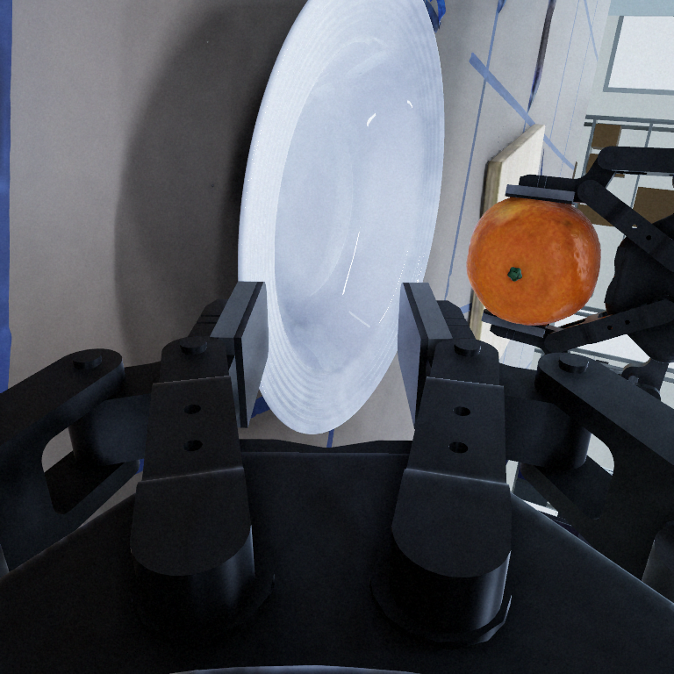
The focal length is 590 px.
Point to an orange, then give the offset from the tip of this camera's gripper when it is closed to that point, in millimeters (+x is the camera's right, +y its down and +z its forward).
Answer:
(514,283), offset (98, -26, 169)

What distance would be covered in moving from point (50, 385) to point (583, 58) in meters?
1.266

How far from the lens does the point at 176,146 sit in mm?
216

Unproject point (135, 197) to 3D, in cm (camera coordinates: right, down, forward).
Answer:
(-6.9, -4.8, 20.3)

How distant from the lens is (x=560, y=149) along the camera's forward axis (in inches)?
44.16

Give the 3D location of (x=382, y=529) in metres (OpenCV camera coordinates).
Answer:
(0.006, 0.023, 0.072)

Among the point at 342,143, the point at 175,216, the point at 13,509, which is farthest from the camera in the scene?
the point at 342,143

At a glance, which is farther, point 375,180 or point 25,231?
point 375,180

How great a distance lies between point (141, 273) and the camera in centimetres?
21.4

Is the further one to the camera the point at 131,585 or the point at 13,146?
the point at 13,146

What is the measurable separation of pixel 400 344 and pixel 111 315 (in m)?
0.108

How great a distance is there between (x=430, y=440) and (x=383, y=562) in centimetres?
1.8

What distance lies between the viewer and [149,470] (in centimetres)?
7.3

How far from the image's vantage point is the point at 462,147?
53.9 cm

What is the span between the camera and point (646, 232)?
12.01 inches

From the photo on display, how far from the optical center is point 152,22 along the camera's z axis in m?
0.193

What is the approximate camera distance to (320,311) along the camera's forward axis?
1.101 feet

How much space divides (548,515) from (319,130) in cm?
156.9
